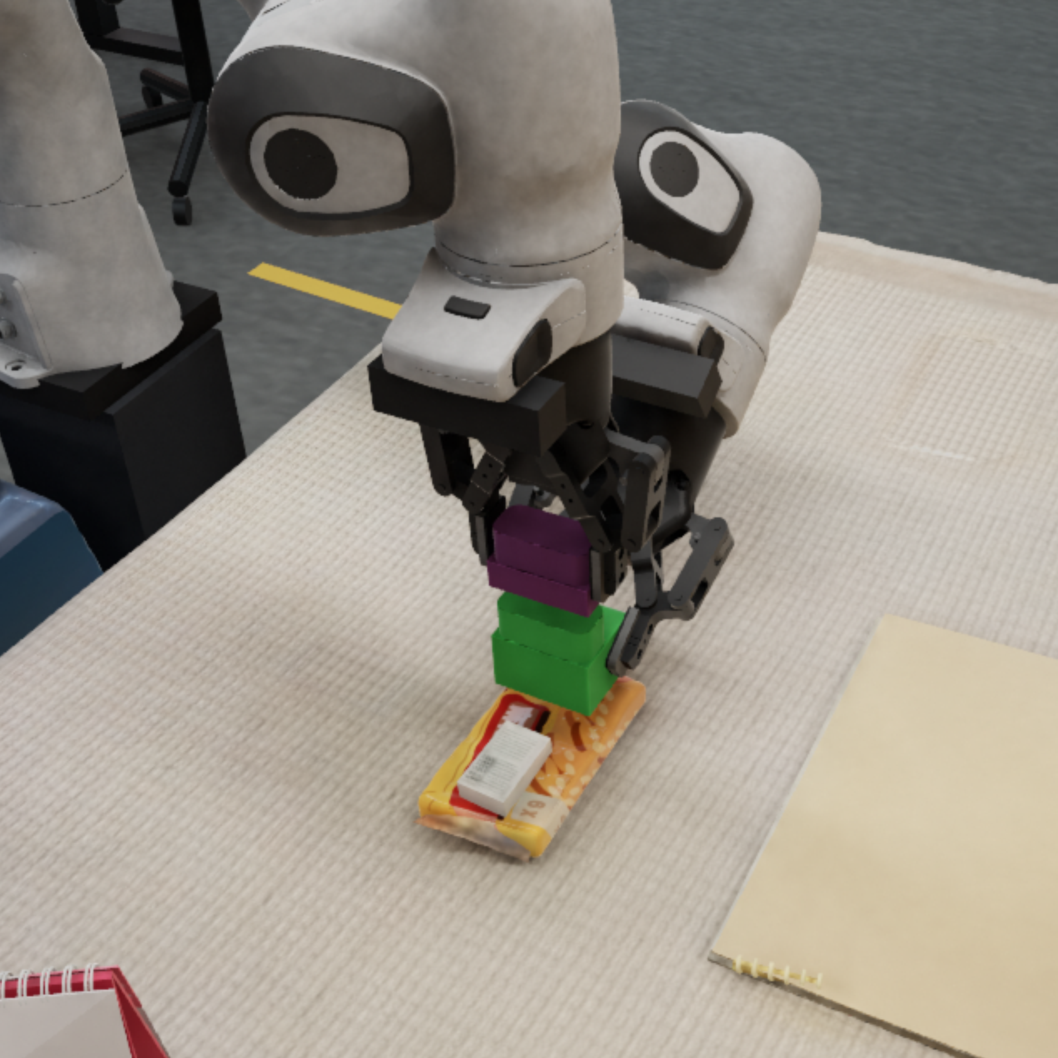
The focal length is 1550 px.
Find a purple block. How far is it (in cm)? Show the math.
Location: (548, 563)
Opposite edges: (494, 541), (588, 571)
Size in pixels = sqrt((588 - 494)^2 + (571 - 541)^2) = 99 px
Actual size: about 5.6 cm
Depth = focal length * actual size / size in pixels = 1550 * 5.6 / 99 = 87.7 cm
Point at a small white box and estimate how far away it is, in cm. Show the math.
Location: (516, 743)
Opposite edges: (477, 805), (530, 730)
Size in pixels = sqrt((530 - 477)^2 + (805 - 730)^2) = 92 px
Actual size: about 5.5 cm
Depth = focal length * actual size / size in pixels = 1550 * 5.5 / 92 = 92.7 cm
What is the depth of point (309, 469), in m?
1.150
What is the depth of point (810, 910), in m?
0.819
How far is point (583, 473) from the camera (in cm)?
78.4
